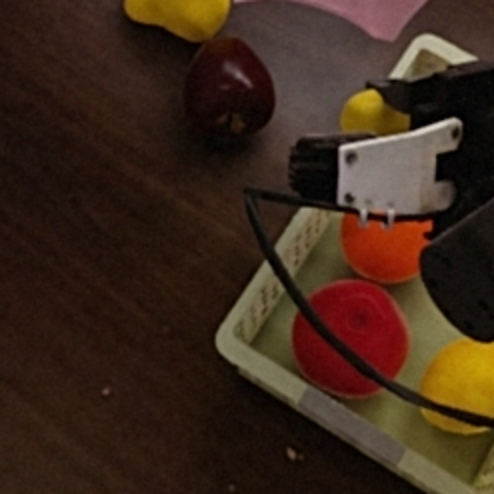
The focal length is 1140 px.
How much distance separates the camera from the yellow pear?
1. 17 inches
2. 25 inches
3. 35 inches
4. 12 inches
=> 3
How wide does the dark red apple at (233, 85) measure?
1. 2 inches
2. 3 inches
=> 2
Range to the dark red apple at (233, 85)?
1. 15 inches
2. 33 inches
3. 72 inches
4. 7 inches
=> 2
